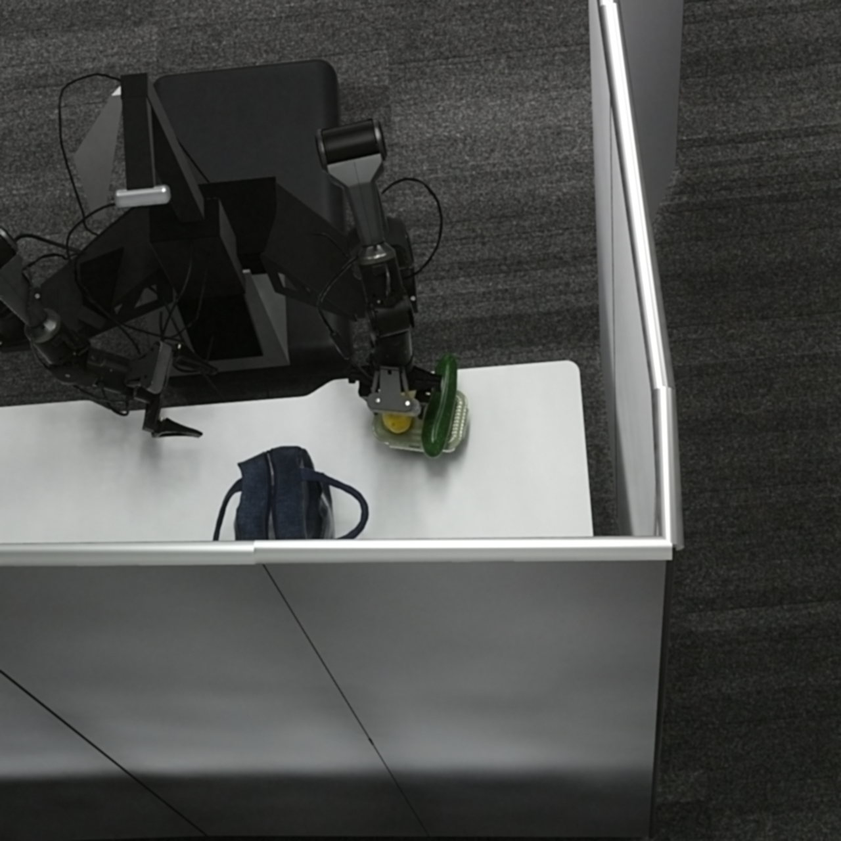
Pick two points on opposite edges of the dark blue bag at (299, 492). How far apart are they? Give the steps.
Real span ≈ 20.3 cm
Edge pixels: (226, 493), (359, 492)
Apparent span = √((359 − 226)² + (493 − 492)²) = 133 px
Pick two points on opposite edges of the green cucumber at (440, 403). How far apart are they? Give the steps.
Real span ≈ 17.3 cm
Edge pixels: (429, 457), (451, 354)
Apparent span = √((451 − 429)² + (457 − 354)²) = 105 px
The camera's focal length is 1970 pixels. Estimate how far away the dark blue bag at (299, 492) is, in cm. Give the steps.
Distance = focal length × real span ÷ apparent span = 1970 × 20.3 ÷ 133 = 300.7 cm
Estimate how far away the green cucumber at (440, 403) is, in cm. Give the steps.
Distance = focal length × real span ÷ apparent span = 1970 × 17.3 ÷ 105 = 324.6 cm
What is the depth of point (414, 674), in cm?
238.5
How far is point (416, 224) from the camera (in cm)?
407.3
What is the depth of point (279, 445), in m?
3.18
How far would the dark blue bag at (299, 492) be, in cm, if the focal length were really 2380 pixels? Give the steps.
Distance = focal length × real span ÷ apparent span = 2380 × 20.3 ÷ 133 = 363.3 cm
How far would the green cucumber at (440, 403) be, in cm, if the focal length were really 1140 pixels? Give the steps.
Distance = focal length × real span ÷ apparent span = 1140 × 17.3 ÷ 105 = 187.8 cm
